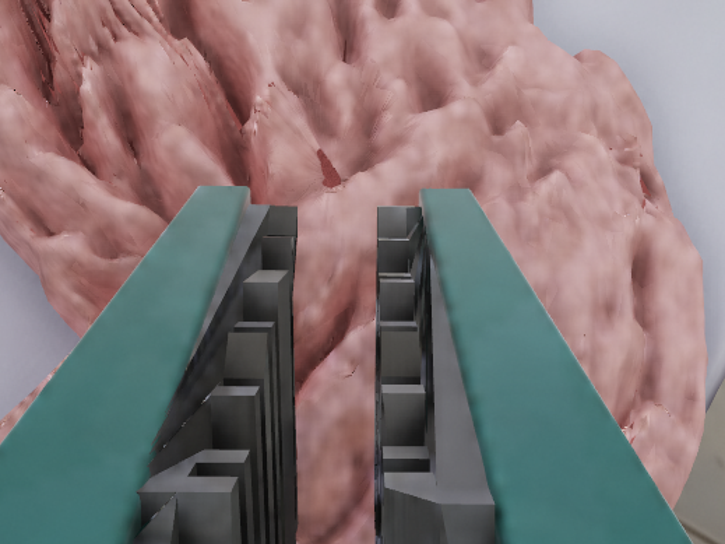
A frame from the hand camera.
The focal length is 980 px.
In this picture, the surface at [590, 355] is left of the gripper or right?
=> Right.
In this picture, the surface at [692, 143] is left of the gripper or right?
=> Right.
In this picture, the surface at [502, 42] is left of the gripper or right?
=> Right.
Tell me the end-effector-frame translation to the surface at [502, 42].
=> 1.8 cm to the right, 1.8 cm up, 3.9 cm forward.
